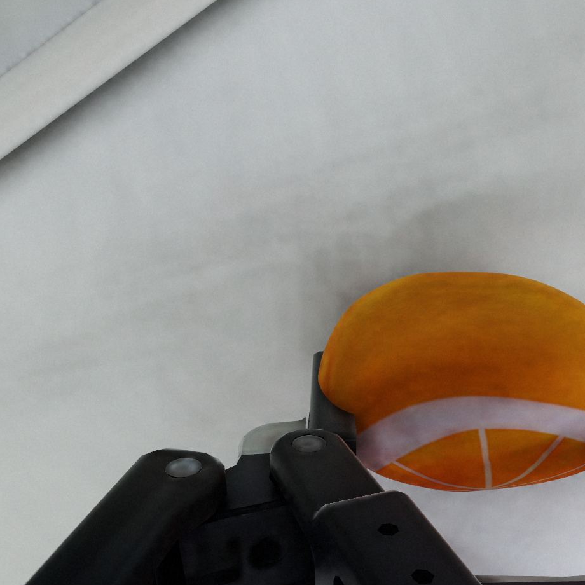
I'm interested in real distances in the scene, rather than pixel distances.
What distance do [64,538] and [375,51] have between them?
0.149 m

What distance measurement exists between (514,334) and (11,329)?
0.126 m

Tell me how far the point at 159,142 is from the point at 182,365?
0.180ft

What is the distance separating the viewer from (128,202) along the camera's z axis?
0.191 m

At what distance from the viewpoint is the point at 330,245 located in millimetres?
193

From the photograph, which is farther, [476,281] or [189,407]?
[189,407]

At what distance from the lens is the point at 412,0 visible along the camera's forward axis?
0.578ft

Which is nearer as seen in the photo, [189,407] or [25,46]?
[25,46]

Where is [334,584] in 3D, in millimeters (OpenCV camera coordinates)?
(5, 35, 96)

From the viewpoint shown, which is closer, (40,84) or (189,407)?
(40,84)

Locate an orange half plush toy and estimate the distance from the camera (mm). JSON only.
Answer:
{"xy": [503, 421], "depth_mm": 132}

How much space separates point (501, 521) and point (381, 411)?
0.301ft

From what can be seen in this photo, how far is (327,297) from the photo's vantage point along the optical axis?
7.77 inches

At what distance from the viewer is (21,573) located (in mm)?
223

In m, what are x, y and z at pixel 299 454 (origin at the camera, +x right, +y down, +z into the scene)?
(0.001, 0.024, 0.119)

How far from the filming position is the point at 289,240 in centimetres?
19.3

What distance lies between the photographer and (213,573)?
0.383ft

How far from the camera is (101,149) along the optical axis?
187mm
